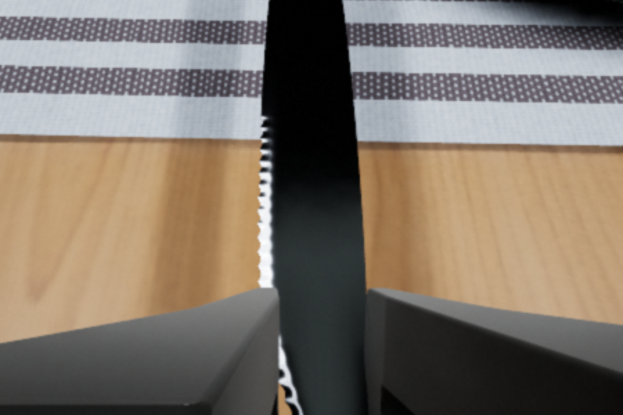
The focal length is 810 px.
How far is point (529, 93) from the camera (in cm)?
22.6
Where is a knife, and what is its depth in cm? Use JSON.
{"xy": [330, 288], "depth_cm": 11.0}
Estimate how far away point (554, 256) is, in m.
0.19
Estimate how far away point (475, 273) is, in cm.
18.8
